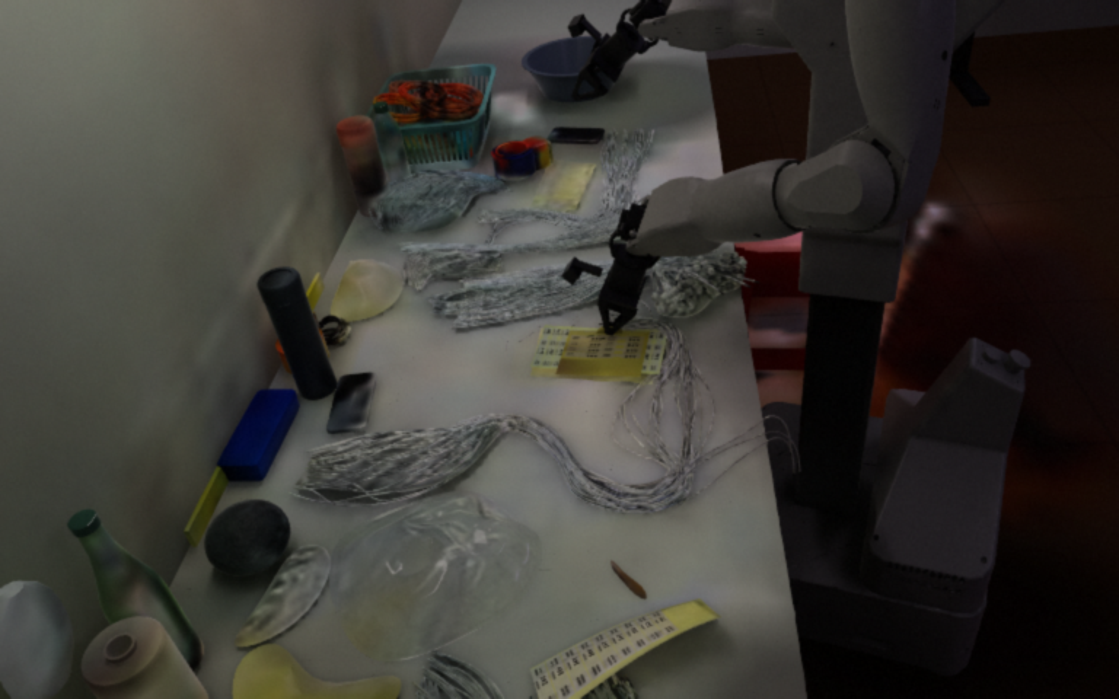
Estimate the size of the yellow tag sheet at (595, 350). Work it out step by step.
Real span ≈ 14.2 cm
Edges: (564, 350), (645, 352)
Span in the image = √((645 − 564)² + (352 − 350)²) = 81 px
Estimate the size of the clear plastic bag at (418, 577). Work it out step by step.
Real span ≈ 28.3 cm
Edges: (335, 611), (534, 531)
Span in the image = √((534 − 335)² + (611 − 531)²) = 214 px
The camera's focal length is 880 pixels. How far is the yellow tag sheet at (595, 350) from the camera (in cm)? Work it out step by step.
Distance from the camera = focal length × real span ÷ span in the image = 880 × 14.2 ÷ 81 = 154.3 cm
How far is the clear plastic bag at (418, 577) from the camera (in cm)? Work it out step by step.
Distance from the camera = focal length × real span ÷ span in the image = 880 × 28.3 ÷ 214 = 116.4 cm
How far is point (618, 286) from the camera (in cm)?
146.2
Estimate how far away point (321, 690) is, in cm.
105.5
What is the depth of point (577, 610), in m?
1.121
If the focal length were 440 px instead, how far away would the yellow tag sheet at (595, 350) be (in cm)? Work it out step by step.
Distance from the camera = focal length × real span ÷ span in the image = 440 × 14.2 ÷ 81 = 77.1 cm
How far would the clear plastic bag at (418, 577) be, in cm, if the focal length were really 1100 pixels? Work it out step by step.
Distance from the camera = focal length × real span ÷ span in the image = 1100 × 28.3 ÷ 214 = 145.5 cm
